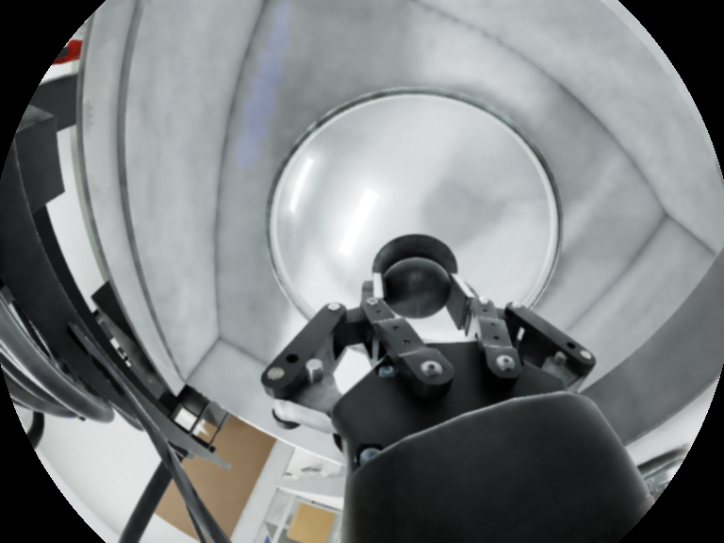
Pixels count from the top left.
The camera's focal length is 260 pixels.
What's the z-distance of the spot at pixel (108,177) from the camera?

4.7 inches

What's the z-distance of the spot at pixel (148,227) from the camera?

6.9 inches

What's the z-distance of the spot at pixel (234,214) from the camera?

10.7 inches

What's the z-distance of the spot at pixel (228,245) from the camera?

11.9 inches

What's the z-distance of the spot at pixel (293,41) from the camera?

6.0 inches

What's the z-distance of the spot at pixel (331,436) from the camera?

16.0 inches

